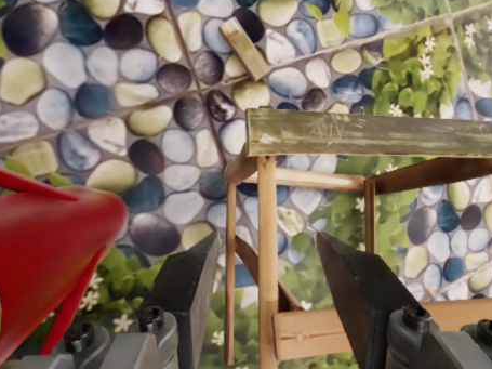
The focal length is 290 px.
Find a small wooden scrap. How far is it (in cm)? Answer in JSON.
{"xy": [252, 56], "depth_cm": 36.6}
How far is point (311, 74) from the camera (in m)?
0.400
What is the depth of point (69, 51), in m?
0.328
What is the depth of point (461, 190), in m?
0.469
